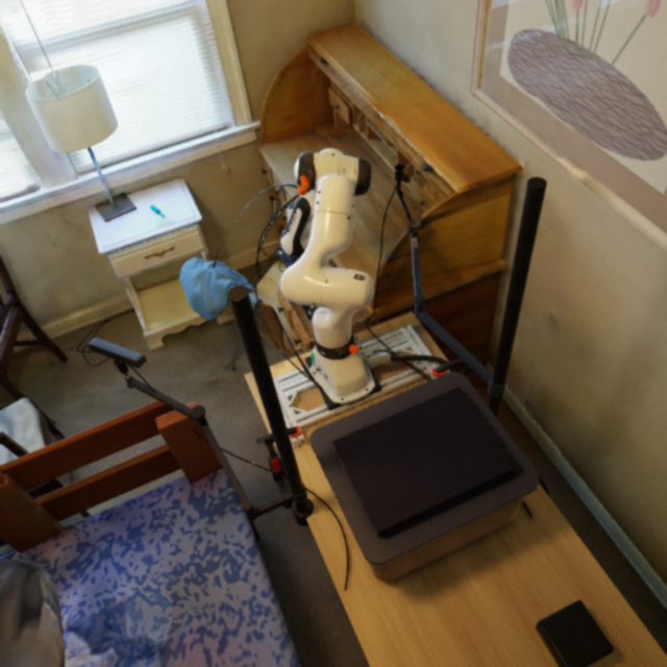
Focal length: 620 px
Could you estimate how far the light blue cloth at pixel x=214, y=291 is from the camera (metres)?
Depth: 2.31 m.

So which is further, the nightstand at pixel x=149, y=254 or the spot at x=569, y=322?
Looks like the nightstand at pixel x=149, y=254.

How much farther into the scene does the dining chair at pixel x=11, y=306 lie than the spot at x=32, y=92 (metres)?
The dining chair at pixel x=11, y=306 is 0.44 m farther back.

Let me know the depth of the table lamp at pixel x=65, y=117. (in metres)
Maybe 2.39 m.

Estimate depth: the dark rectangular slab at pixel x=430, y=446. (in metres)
Close to 1.48 m.

